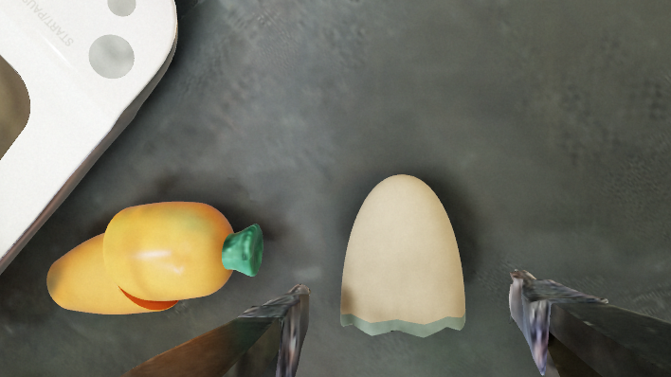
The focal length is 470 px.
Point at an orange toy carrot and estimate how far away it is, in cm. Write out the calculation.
Location: (137, 251)
Edges: (103, 251), (262, 251)
Span in pixels = 262 - 103 = 159 px
Real span ≈ 5.4 cm
Depth = focal length * real span / span in pixels = 470 * 5.4 / 159 = 16.0 cm
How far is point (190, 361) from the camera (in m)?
0.095
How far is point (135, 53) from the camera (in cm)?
14.8
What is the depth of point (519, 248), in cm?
17.9
